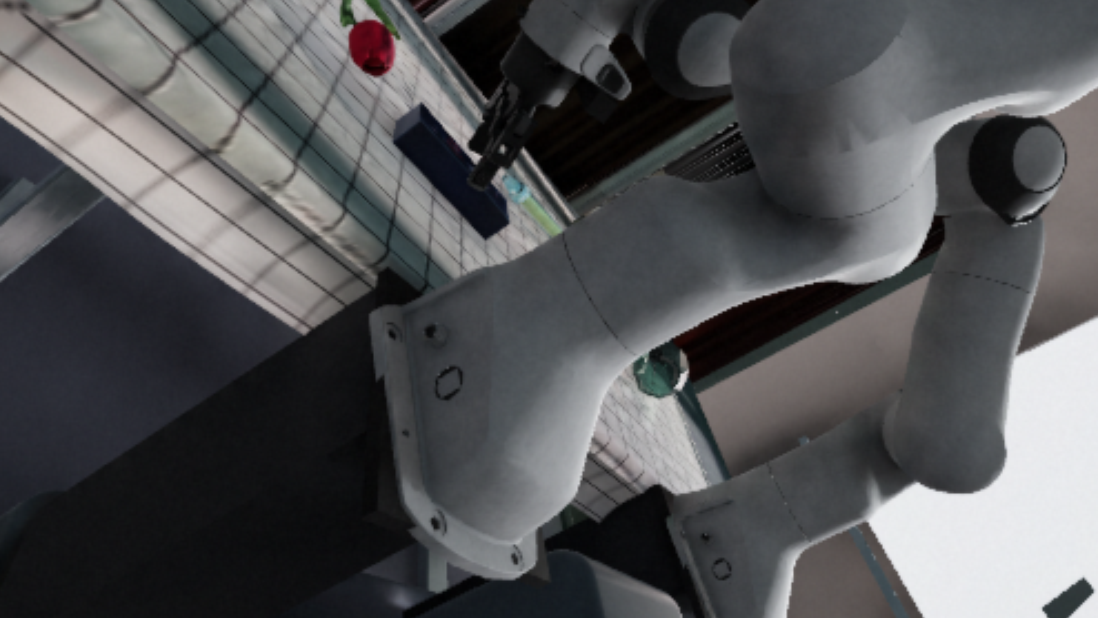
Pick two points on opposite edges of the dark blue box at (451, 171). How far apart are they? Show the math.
Physical size ≈ 16.6 cm
Edges: (402, 116), (502, 228)
Size in pixels = √((502 − 402)² + (228 − 116)²) = 150 px
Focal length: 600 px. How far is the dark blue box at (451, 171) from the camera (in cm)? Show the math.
Distance = focal length × physical size ÷ size in pixels = 600 × 16.6 ÷ 150 = 66.4 cm
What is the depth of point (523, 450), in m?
0.365
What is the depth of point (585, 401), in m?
0.409
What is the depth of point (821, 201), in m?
0.375
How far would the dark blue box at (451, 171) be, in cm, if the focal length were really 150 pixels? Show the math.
Distance = focal length × physical size ÷ size in pixels = 150 × 16.6 ÷ 150 = 16.6 cm
